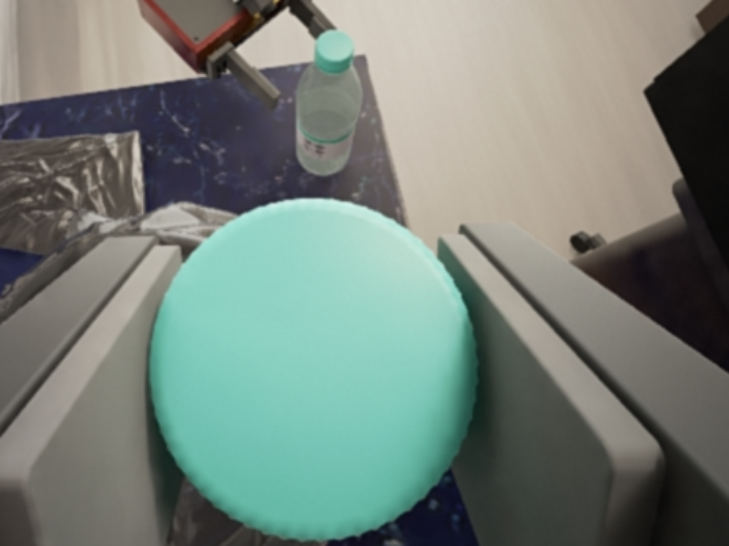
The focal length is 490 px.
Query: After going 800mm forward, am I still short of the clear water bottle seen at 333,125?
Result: no
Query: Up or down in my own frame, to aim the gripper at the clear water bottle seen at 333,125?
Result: down
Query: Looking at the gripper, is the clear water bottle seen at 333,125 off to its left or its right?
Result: right
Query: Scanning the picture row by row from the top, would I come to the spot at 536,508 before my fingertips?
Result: no
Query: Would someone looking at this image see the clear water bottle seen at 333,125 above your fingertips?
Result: yes
